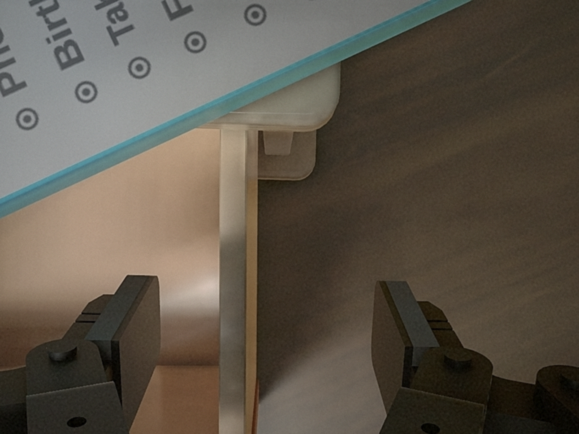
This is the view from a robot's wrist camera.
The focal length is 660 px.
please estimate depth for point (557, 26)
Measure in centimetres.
The distance from the camera to point (557, 26) is 24.2 cm.
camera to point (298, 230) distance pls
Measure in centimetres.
From the viewpoint of this photo, point (298, 230) is 23.6 cm away.
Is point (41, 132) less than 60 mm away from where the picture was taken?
Nope.
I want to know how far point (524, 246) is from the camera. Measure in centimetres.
The depth of point (524, 246) is 23.8 cm.
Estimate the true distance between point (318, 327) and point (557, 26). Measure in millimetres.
Point (318, 327) and point (557, 26) sit about 139 mm from each other.
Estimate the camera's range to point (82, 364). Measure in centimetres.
The depth of point (82, 364) is 11.2 cm.
